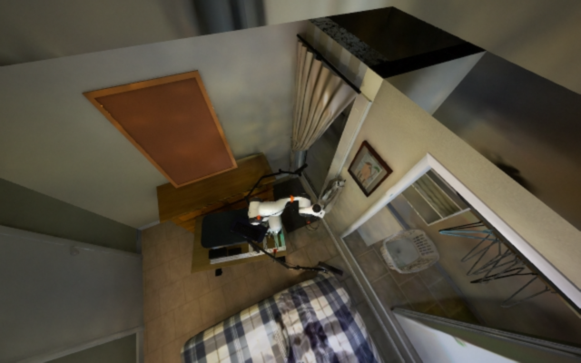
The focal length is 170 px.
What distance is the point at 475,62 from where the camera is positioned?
1.21m

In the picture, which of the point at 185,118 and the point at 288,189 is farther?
the point at 288,189

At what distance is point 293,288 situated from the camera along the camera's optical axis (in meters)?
1.80

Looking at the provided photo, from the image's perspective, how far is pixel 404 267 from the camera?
7.008 ft

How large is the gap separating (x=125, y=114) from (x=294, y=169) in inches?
81.85

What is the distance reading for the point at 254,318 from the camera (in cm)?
160.5

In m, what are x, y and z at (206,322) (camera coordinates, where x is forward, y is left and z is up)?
(2.132, 1.031, -1.734)

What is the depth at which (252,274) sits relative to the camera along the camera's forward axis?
2.41 m

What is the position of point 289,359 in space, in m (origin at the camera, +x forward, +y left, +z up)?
(1.461, 0.011, -1.501)

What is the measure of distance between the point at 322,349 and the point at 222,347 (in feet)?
2.83

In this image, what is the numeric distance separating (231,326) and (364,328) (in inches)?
48.50

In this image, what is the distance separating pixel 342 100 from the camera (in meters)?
1.22

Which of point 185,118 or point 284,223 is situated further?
point 284,223

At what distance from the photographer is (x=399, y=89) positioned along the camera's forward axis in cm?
110.3

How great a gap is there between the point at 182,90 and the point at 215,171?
97.1cm

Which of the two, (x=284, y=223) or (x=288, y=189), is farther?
(x=288, y=189)

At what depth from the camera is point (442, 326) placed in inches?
51.40
